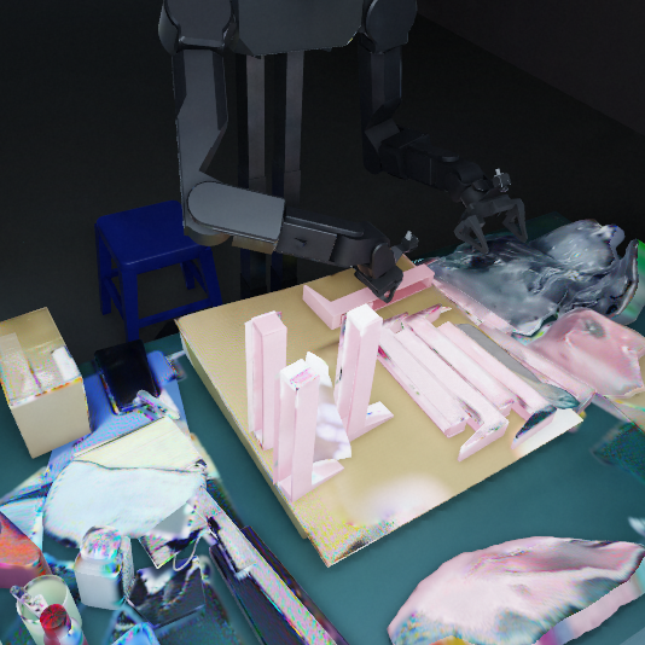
[request] Roughly how far is the spot at pixel (250, 433) from the long flat black case seen at (273, 631) in the actual scene?
[A] 12.4 inches [B] 5.6 inches [C] 2.6 inches [D] 1.2 inches
[reply] A
[request] Roughly how far is the spot at pixel (161, 557) from the large tan cardboard sheet seen at (338, 519) in the actual scene?
[A] 32.0 inches [B] 11.0 inches [C] 18.8 inches
[reply] B
[request] Roughly how far is the spot at pixel (592, 576) from the spot at pixel (143, 410) in the actual scene?
[A] 10.4 inches [B] 5.9 inches [C] 18.5 inches [D] 32.8 inches
[reply] D
[request] Roughly how far is the spot at pixel (163, 396) from the spot at pixel (402, 370) in the actual scene?
[A] 31.3 inches [B] 89.2 inches [C] 18.5 inches [D] 52.8 inches
[reply] C
[request] What is the depth value of the long flat black case seen at (273, 631)?
[A] 37.1 inches [B] 55.9 inches [C] 16.3 inches [D] 24.6 inches
[reply] A
[request] does the spot at pixel (592, 576) sit further than 62 inches away from the lens
[A] Yes [B] No
[reply] B
[request] What distance is the spot at pixel (161, 557) from the camera at?
[A] 57.8 inches [B] 39.9 inches
[reply] B
